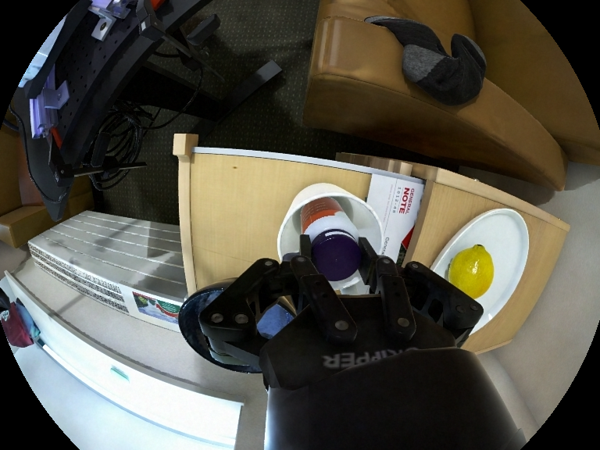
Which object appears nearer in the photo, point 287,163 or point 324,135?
point 287,163

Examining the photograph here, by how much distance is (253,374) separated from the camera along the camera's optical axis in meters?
0.415

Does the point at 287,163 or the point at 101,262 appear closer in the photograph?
the point at 287,163

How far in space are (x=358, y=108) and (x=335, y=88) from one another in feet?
0.346

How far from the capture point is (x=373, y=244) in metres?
0.194

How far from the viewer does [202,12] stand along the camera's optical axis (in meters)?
0.633

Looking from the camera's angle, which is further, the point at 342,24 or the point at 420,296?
the point at 342,24

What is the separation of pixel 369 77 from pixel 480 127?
0.639 feet

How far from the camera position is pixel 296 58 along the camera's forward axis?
0.756 m

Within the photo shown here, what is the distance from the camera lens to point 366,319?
0.268ft

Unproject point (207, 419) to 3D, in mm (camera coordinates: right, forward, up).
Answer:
(-262, 396, -551)

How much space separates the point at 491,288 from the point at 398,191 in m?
0.276

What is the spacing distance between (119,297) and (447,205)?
76.9 centimetres

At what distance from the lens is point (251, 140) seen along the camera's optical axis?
883 millimetres

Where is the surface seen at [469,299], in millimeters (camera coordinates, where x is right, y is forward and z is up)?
(90, 85, -39)

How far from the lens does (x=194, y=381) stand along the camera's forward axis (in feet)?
1.176

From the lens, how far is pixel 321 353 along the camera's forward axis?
0.216 feet

